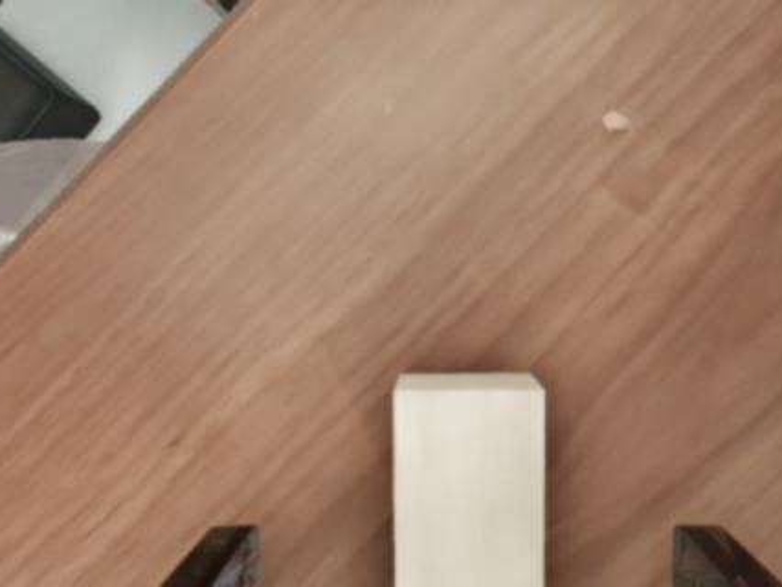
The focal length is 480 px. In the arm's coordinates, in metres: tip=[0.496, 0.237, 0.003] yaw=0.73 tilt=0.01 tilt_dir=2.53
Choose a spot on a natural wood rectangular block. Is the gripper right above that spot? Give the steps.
Natural wood rectangular block: pixel (441, 507)
Where the gripper would land: (460, 537)
Offset right in the image: about -0.004 m
Offset up in the image: about 0.006 m
Image right, in the arm's axes = (cos(yaw), sin(yaw)) = (cos(0.73), sin(0.73)) = (0.745, 0.667)
Image up, in the arm's axes = (-sin(yaw), cos(yaw)) = (-0.667, 0.745)
Move = offset right * image right + offset up * image up = -0.004 * (0.745, 0.667) + 0.006 * (-0.667, 0.745) = (-0.007, 0.002) m
Target = tip + move = (0.496, 0.237) + (-0.007, 0.002) = (0.489, 0.239) m
Length of the move = sqrt((-0.007)^2 + 0.002^2) = 0.007 m
Lined up (within 0.02 m)? 0.007 < 0.02, so yes
